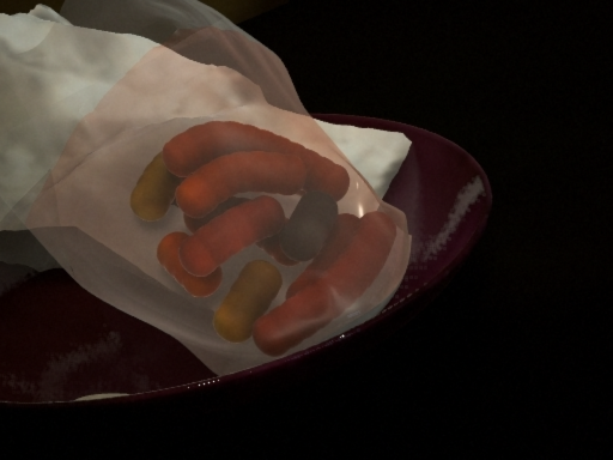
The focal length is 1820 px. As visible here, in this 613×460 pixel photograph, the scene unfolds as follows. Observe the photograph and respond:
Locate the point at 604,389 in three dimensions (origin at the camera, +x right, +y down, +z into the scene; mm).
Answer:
(74, 40, 453)

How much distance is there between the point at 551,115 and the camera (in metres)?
0.629

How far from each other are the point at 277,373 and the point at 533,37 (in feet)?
0.978

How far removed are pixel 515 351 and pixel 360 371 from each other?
4.1 cm

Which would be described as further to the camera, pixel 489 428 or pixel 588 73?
pixel 588 73

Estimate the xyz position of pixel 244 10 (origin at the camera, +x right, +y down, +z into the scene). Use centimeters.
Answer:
(-2.7, -9.6, 79.7)

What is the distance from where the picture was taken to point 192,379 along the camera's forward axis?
49.2 cm

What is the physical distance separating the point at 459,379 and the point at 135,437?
0.281ft

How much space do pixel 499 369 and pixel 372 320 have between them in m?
0.040

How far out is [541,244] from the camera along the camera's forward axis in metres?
0.536

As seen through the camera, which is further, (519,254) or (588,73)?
(588,73)

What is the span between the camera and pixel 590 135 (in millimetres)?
606

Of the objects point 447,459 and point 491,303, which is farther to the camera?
point 491,303

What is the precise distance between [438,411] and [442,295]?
0.065m

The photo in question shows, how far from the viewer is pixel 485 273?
0.525m

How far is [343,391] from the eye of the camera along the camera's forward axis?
0.477 meters

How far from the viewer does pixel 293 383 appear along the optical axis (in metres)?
0.459

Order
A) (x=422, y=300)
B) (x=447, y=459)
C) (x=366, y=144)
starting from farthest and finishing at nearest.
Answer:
1. (x=366, y=144)
2. (x=422, y=300)
3. (x=447, y=459)

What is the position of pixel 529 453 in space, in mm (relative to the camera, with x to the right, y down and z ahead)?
(53, 53, 433)

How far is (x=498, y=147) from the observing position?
61.1cm

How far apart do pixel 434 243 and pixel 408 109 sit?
0.140 metres

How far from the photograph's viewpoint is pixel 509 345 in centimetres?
48.3

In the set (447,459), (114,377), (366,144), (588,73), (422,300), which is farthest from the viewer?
(588,73)
